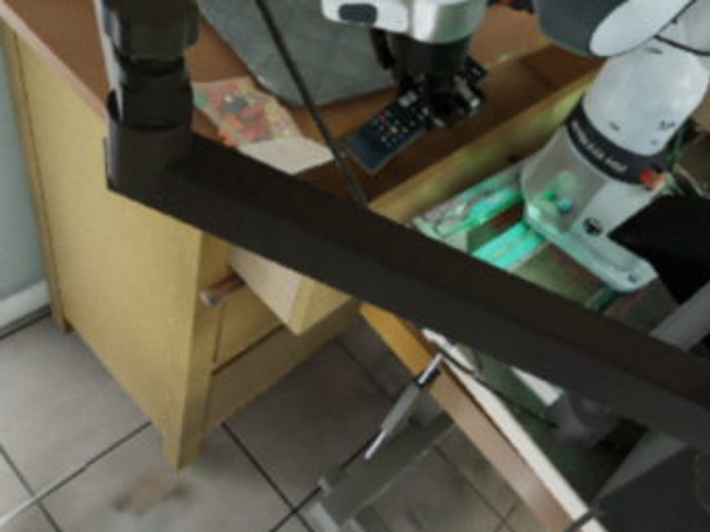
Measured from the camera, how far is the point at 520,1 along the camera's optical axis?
51.4cm

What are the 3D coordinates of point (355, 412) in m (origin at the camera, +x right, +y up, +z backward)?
(0.010, -0.320, -1.472)

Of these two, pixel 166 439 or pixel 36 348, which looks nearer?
pixel 166 439

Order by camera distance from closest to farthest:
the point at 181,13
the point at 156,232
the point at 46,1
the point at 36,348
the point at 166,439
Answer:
the point at 181,13 < the point at 46,1 < the point at 156,232 < the point at 166,439 < the point at 36,348

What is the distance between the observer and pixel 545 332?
0.199 metres

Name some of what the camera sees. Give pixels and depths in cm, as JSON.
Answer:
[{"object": "black remote control", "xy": [377, 131], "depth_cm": 65.8}]

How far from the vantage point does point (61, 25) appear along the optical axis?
66.7 cm

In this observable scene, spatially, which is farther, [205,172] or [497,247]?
[497,247]

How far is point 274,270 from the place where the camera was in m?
0.764

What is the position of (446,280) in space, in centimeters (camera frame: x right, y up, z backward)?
(2.9, -0.4, -20.3)

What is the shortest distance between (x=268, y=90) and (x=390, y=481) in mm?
806

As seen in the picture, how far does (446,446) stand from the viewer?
1.476 metres

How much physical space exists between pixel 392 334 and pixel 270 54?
0.343 m

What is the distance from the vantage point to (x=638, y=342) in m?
0.204

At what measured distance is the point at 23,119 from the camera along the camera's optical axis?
0.967m

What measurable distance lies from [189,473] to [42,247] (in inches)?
19.54

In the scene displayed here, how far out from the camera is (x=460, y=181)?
0.826m

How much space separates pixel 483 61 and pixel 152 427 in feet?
3.174
